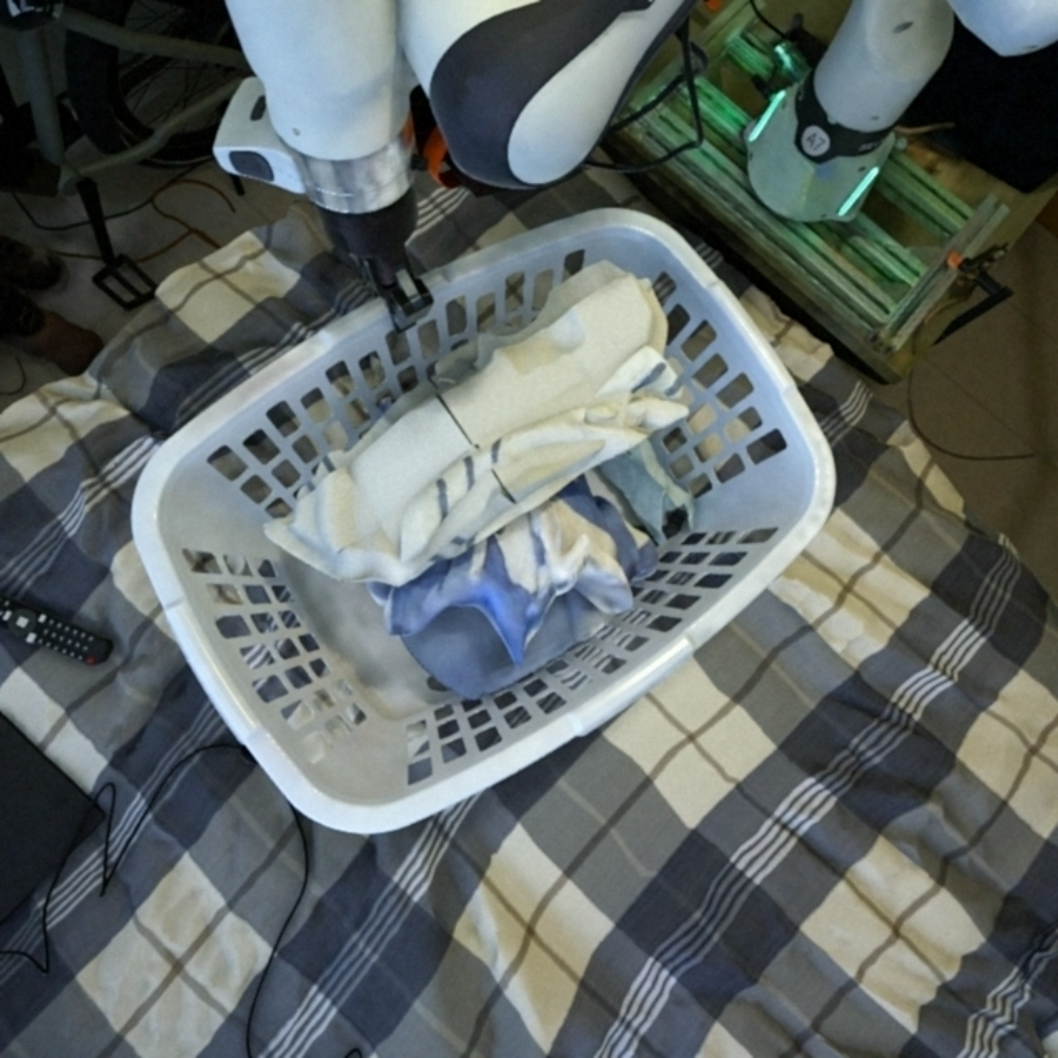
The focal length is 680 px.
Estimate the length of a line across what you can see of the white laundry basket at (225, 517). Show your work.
Real span: about 59.5 cm
Edge pixels: (208, 695), (758, 328)
Span in pixels = sqrt((758 - 208)^2 + (695 - 328)^2) = 661 px
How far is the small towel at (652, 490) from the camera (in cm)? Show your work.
Real span: about 5.9 cm
Edge pixels: (631, 507), (669, 478)
Span in pixels = sqrt((669 - 631)^2 + (507 - 478)^2) = 48 px
Distance = focal length * real span / span in pixels = 680 * 5.9 / 48 = 83.6 cm
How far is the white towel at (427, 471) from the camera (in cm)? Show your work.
Real span: about 40.6 cm
Edge pixels: (295, 555), (666, 322)
Span in pixels = sqrt((666 - 295)^2 + (555 - 322)^2) = 438 px
Distance = focal length * real span / span in pixels = 680 * 40.6 / 438 = 63.0 cm
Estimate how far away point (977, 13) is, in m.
0.586
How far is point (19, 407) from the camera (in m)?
0.852
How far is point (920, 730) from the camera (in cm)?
84.8
